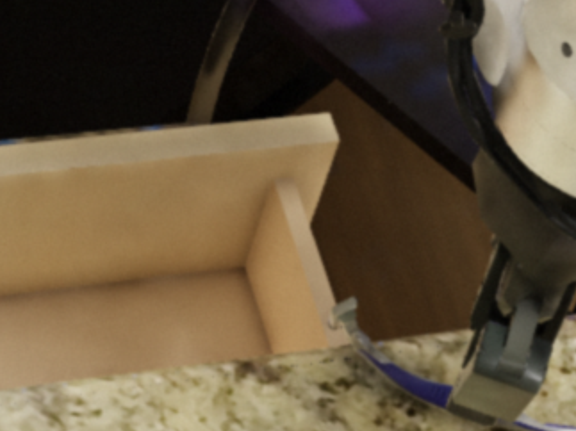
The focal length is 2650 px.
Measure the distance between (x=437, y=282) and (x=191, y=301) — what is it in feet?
3.057

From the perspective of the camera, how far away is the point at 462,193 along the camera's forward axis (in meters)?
2.293

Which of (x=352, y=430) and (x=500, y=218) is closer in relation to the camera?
(x=500, y=218)

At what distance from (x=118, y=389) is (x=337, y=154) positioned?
1.196 m

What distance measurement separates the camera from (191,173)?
4.115 feet

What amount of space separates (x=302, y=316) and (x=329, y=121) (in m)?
0.095

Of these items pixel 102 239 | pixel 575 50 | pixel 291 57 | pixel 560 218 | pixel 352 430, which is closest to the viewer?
pixel 575 50

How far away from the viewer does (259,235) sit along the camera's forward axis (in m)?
1.307

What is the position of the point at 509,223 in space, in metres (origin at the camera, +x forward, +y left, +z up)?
(0.989, -0.083, -0.003)

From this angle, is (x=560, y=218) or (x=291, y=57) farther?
(x=291, y=57)

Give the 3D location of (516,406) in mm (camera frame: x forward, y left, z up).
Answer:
(1027, -89, -74)

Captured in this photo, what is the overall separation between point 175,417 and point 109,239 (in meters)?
0.194

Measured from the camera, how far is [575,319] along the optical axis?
1179mm

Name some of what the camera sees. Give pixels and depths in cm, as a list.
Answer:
- razor (387, 367): 112.7 cm

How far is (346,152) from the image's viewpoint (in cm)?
229.4

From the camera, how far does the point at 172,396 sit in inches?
43.71

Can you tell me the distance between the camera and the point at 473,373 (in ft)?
3.293

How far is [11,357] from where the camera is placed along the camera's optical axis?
4.180 ft
